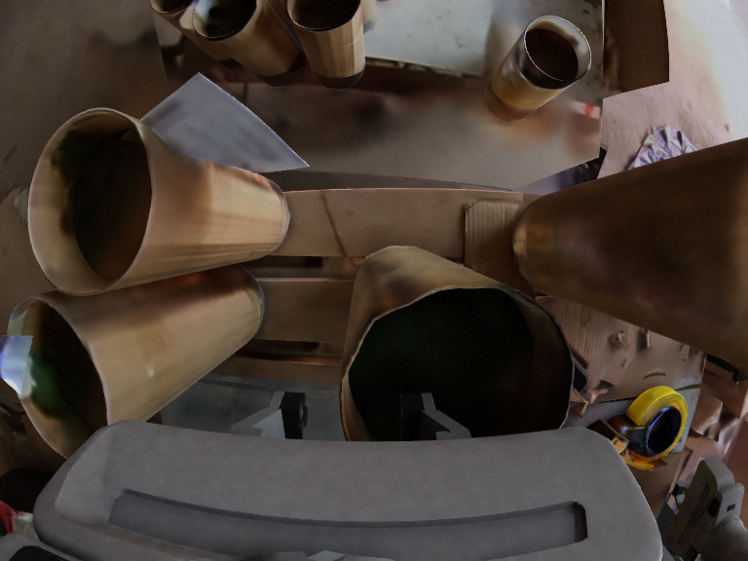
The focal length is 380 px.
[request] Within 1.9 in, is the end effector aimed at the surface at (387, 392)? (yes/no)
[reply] Yes.
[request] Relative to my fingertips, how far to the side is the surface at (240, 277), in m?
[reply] Left: 0.159 m.
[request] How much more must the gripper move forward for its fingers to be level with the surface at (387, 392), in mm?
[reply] Roughly 31 mm.
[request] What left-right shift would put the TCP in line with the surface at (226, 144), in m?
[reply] Left: 0.078 m.
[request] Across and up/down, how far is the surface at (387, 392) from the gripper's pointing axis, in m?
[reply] Right: 0.018 m / down: 0.013 m.
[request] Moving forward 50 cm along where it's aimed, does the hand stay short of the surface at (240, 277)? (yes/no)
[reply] No.
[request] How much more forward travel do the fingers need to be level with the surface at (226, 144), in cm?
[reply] Roughly 6.3 cm.
